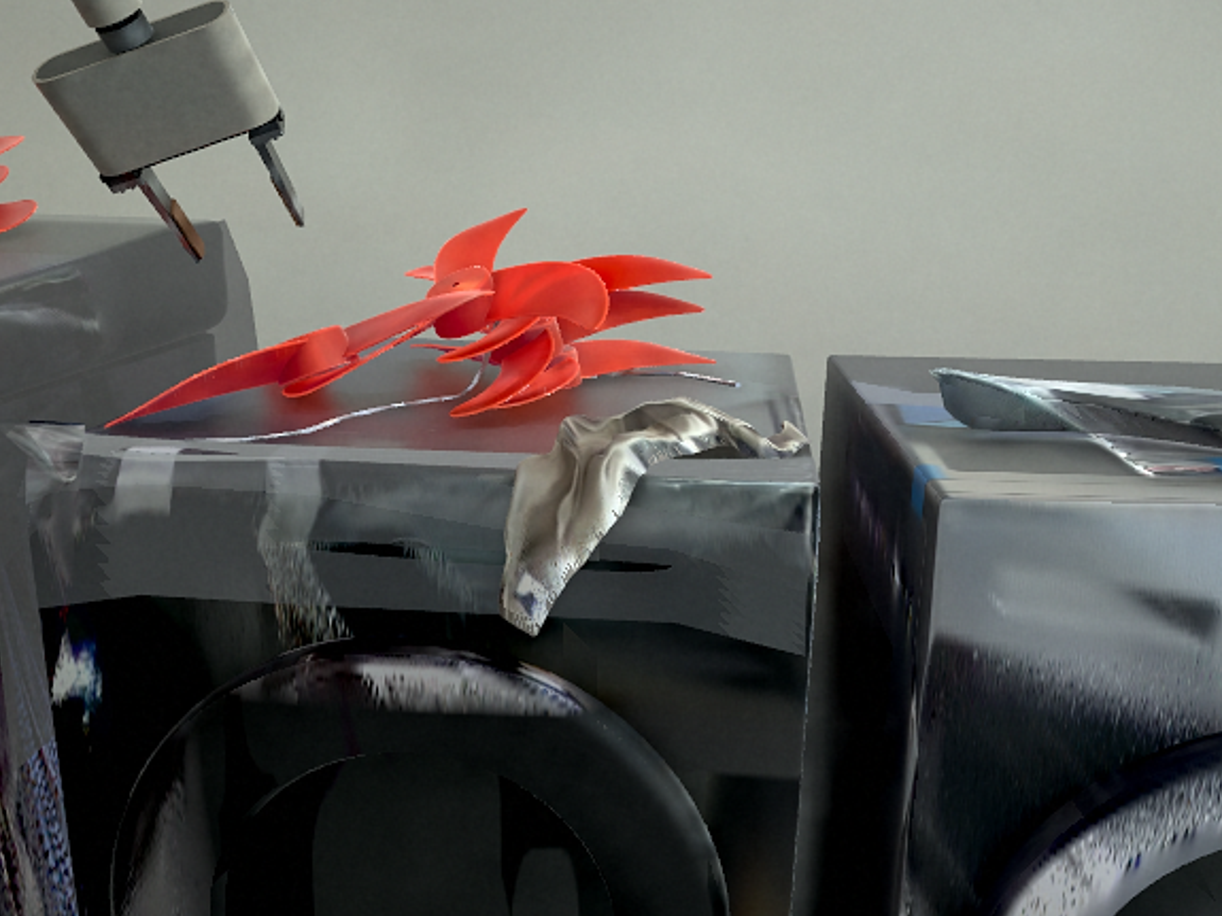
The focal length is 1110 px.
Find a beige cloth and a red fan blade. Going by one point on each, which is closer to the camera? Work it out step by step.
Beige cloth: pixel (551, 549), depth ≈ 79.4 cm
Red fan blade: pixel (355, 338), depth ≈ 101.7 cm
Compare the depths: 79.4 < 101.7
Closer to the camera: beige cloth
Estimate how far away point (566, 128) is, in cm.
209.2
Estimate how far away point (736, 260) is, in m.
2.132
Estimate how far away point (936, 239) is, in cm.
209.1
